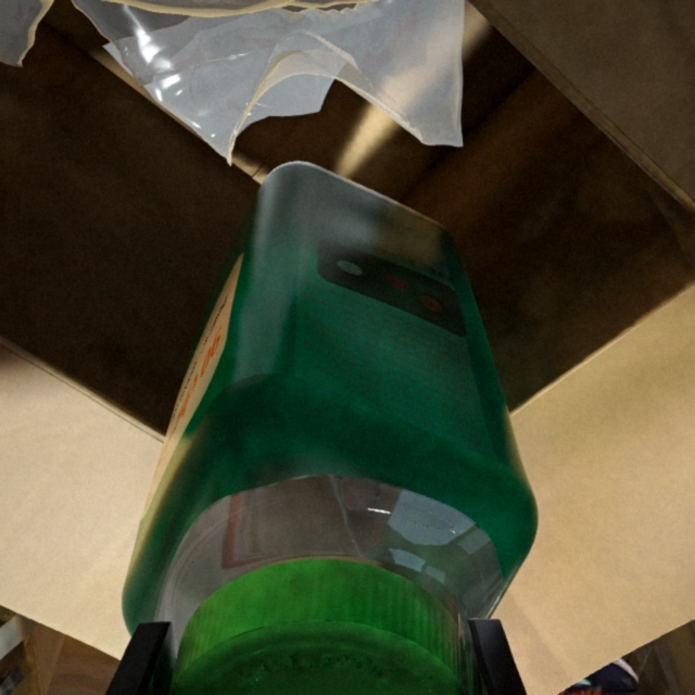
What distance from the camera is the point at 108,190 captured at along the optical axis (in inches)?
14.37

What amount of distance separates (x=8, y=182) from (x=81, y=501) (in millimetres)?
127

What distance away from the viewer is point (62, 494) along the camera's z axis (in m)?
0.28

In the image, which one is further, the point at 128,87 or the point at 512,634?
the point at 128,87

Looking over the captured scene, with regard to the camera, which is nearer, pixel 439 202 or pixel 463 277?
pixel 463 277

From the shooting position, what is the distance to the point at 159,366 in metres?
0.31

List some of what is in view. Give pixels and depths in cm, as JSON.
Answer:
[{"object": "container", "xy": [356, 325], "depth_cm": 20.2}]

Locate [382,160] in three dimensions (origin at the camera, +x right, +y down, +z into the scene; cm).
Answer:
(2.0, -10.6, 46.8)

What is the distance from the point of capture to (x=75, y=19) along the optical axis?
1.415 ft

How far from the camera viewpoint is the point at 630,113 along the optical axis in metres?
0.22

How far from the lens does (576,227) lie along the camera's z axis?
1.026ft

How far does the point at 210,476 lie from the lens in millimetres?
168

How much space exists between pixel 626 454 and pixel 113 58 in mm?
338

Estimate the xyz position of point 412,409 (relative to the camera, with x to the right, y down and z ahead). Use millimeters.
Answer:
(14, 14, 180)

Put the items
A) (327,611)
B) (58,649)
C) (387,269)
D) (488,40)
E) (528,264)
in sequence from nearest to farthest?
(327,611), (387,269), (528,264), (488,40), (58,649)

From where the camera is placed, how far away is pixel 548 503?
27.0 cm

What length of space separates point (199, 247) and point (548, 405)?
192 millimetres

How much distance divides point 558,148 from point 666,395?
0.16 m
